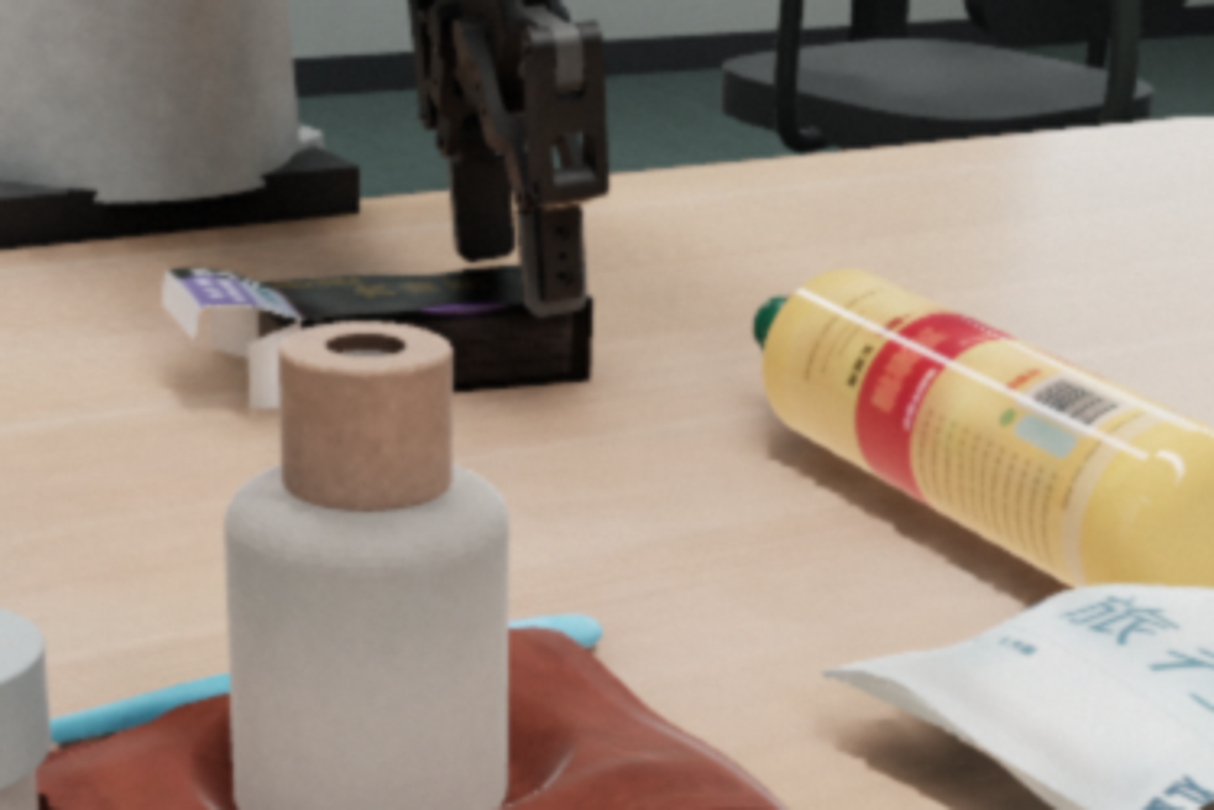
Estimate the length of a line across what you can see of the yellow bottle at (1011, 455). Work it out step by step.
True size ≈ 5.8 cm
Edges: (977, 532), (1056, 357)
Size in pixels = √((1056 − 977)² + (532 − 357)²) = 192 px
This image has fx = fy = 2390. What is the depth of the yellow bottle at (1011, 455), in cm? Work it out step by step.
Depth = focal length × true size / size in pixels = 2390 × 5.8 / 192 = 72.2 cm
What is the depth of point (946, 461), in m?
0.72
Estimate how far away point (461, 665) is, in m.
0.52
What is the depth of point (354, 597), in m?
0.51
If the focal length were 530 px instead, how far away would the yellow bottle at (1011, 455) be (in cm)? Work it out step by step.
Depth = focal length × true size / size in pixels = 530 × 5.8 / 192 = 16.0 cm
